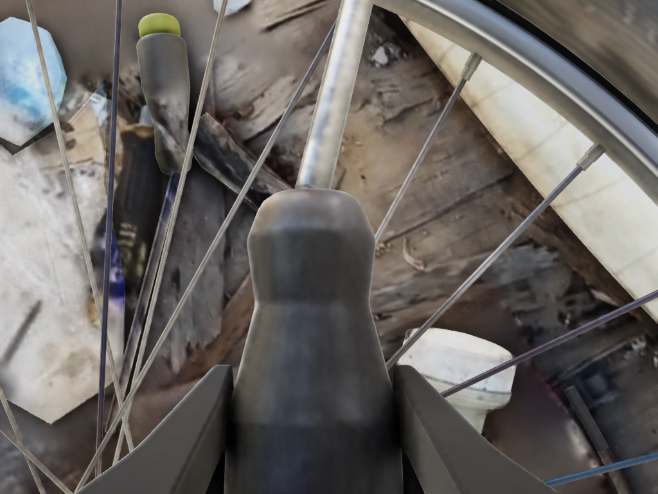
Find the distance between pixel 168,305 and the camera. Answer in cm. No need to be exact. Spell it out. thirty-eight centimetres
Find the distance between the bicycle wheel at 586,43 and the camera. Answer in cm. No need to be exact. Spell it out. nineteen centimetres
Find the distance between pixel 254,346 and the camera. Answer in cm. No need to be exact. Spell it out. ten centimetres
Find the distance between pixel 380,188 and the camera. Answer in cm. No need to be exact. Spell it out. forty centimetres
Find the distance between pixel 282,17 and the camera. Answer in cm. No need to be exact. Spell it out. forty-two centimetres
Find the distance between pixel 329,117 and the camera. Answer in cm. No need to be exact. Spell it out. twelve centimetres
